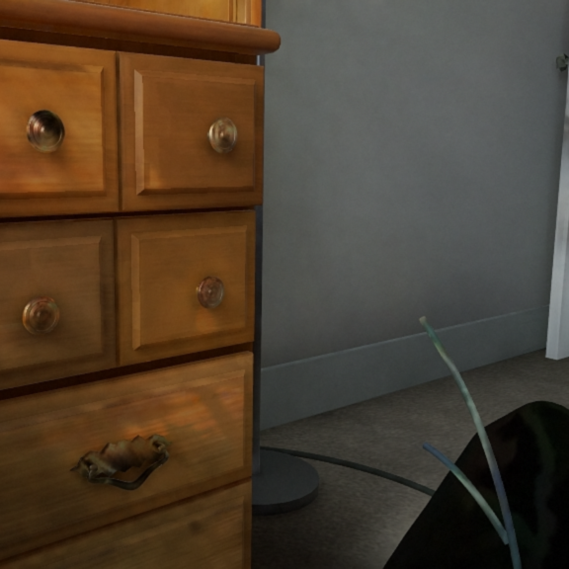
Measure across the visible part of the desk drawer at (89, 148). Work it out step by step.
Physical span ~ 14.0 cm
Edges: (85, 48), (93, 213)
Span in the image = sqrt((93 - 85)**2 + (213 - 48)**2) = 165 px
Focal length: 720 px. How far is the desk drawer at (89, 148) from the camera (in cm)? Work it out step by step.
Distance from the camera = focal length * physical span / span in the image = 720 * 14.0 / 165 = 61.1 cm
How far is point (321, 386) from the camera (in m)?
1.693
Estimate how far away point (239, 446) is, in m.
0.786
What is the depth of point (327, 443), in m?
1.526
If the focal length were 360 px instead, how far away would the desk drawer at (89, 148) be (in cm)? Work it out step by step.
Distance from the camera = focal length * physical span / span in the image = 360 * 14.0 / 165 = 30.5 cm
